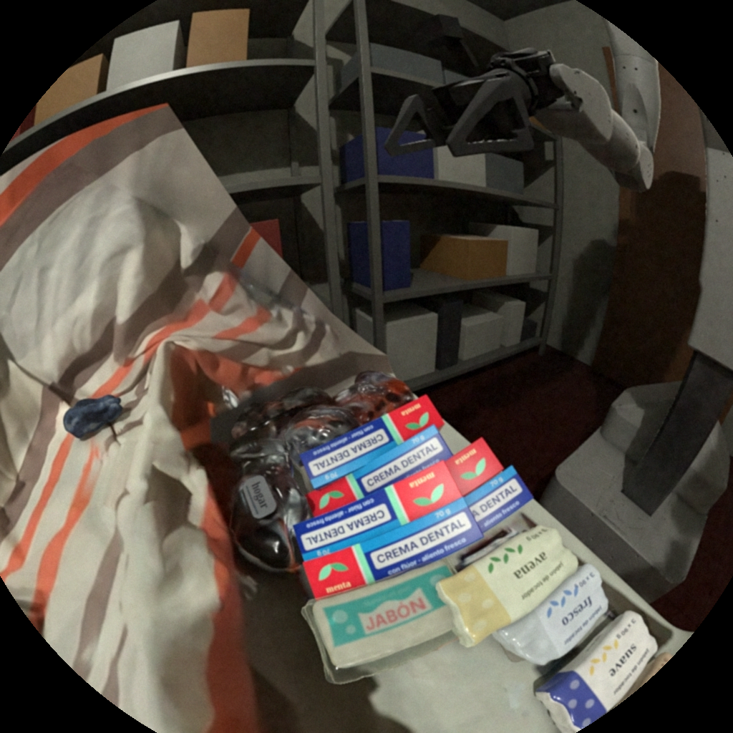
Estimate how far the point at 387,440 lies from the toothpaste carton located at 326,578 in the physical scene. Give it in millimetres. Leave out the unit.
139
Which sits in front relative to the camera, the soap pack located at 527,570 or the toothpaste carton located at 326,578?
soap pack
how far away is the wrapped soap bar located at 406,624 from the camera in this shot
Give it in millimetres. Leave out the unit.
135
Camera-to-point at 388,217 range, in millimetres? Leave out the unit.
1282
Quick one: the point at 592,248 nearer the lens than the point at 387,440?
no
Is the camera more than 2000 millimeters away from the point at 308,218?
no
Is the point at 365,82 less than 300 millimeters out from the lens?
no
